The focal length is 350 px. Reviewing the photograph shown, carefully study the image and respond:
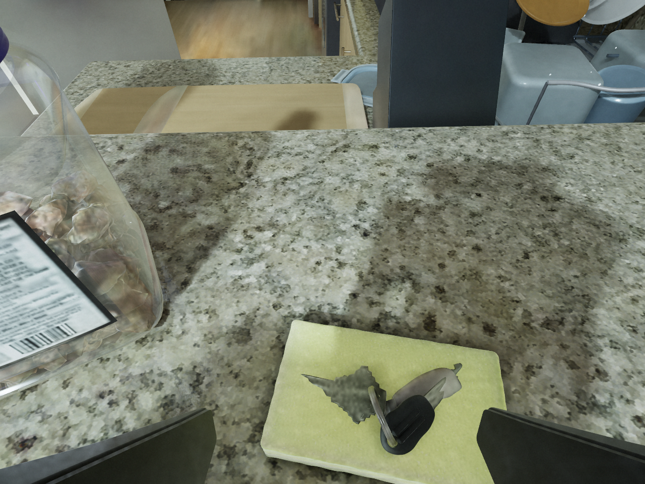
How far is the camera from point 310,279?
24.9 cm

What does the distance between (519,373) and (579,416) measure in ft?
0.109

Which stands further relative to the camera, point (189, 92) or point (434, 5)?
point (189, 92)

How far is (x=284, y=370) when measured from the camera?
0.617 feet

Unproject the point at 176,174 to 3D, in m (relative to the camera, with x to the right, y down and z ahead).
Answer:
(-0.134, -0.062, 0.326)

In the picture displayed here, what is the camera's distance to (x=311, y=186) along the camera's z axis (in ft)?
1.030

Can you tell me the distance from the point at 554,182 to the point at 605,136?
109 millimetres

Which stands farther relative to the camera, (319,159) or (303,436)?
(319,159)

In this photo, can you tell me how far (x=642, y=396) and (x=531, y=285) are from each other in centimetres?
8.0

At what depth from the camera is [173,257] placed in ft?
0.862

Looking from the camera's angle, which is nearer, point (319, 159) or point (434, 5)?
point (319, 159)

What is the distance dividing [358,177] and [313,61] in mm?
536

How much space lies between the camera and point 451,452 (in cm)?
16.2

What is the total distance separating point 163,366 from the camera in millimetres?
210

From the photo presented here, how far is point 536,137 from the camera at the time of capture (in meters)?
0.359

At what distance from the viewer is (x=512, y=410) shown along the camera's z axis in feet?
0.630

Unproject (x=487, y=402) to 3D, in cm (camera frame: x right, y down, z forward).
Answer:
(8.2, 8.0, 17.6)
